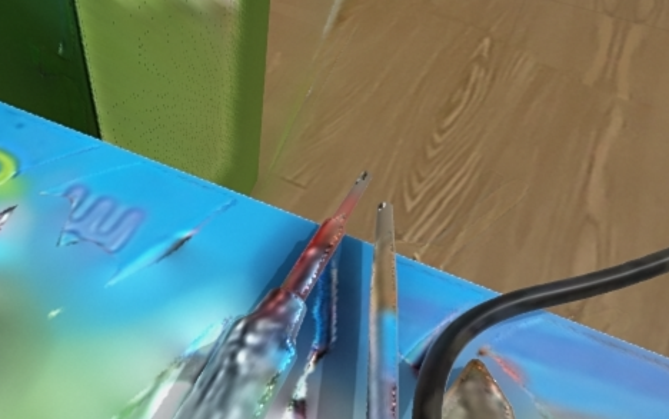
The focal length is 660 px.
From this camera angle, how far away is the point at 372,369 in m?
0.145

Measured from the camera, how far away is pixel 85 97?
0.853 feet

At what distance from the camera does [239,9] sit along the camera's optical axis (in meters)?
0.398

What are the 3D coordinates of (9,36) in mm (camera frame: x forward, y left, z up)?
(253, 130, 69)

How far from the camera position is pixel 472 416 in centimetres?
15.1

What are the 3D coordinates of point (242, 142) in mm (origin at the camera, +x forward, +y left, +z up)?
(496, 72, 49)

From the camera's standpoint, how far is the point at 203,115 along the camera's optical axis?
39.1cm

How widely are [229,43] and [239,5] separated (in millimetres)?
22

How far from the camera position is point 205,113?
1.289ft

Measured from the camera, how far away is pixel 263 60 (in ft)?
1.593

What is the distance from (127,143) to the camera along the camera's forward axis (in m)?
0.298

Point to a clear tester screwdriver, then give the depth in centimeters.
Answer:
[232, 379], 13.4 centimeters
